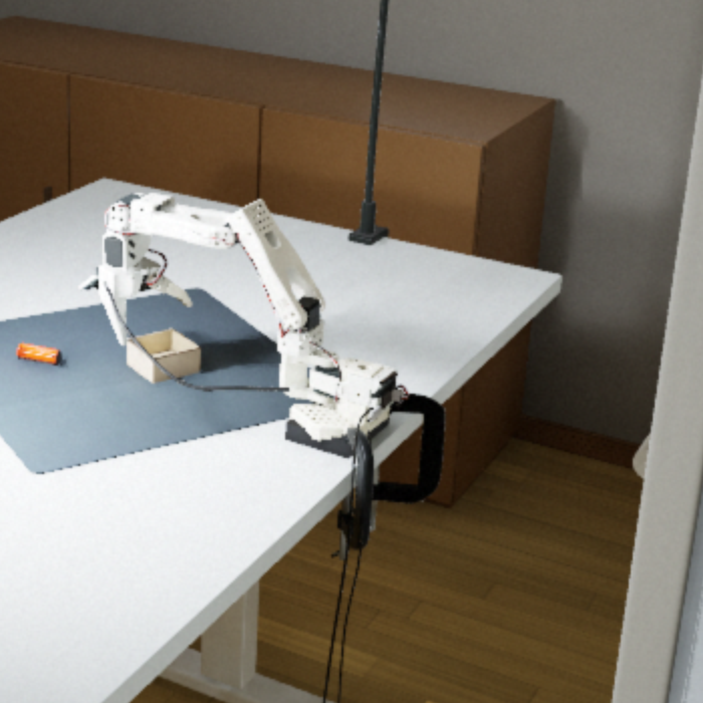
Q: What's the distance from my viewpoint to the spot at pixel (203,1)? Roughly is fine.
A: ~3.4 m
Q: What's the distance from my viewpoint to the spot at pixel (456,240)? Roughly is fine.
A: ~2.8 m
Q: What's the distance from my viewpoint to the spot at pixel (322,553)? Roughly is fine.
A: ~2.9 m
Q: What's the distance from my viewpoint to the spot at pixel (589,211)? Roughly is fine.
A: ~3.2 m
